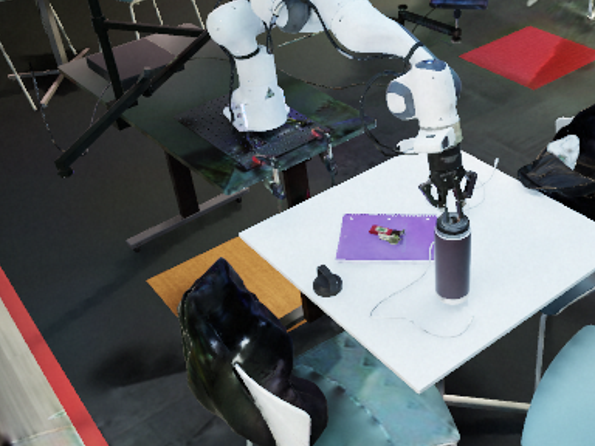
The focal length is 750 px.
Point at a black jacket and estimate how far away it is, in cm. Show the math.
Position in the image: (208, 324)
Edges: (204, 407), (287, 333)
Apparent size = sqrt((287 - 204)**2 + (407 - 333)**2) = 111 px
Physical size ~ 24.2 cm
Distance = focal length * physical size / apparent size = 750 * 24.2 / 111 = 163.5 cm
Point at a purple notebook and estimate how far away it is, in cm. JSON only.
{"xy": [350, 236], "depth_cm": 204.4}
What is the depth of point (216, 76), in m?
2.691
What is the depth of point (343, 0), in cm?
172.0
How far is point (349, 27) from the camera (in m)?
1.707
